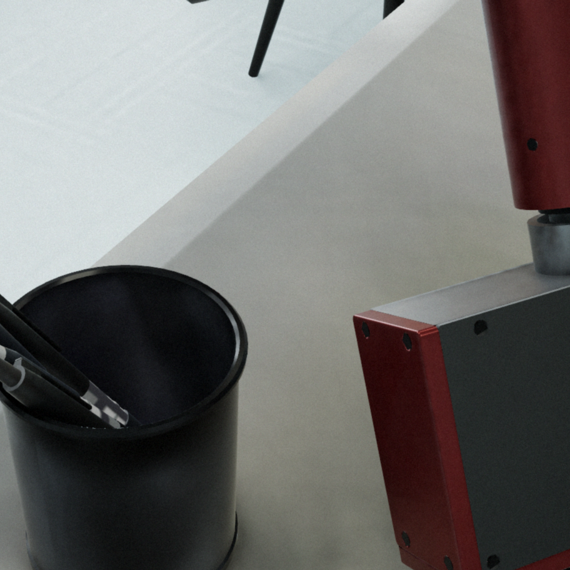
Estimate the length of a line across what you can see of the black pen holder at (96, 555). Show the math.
Real size ≈ 7.9 cm
Edges: (7, 435), (237, 447)
Apparent size = √((237 - 7)² + (447 - 435)²) = 230 px
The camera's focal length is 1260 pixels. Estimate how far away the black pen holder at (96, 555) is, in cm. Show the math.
Distance from the camera = focal length × real size / apparent size = 1260 × 7.9 / 230 = 43.3 cm
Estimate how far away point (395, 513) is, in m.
0.396
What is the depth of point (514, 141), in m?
0.375
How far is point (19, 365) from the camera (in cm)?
39.8
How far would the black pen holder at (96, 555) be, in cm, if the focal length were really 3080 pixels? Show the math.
Distance from the camera = focal length × real size / apparent size = 3080 × 7.9 / 230 = 105.8 cm
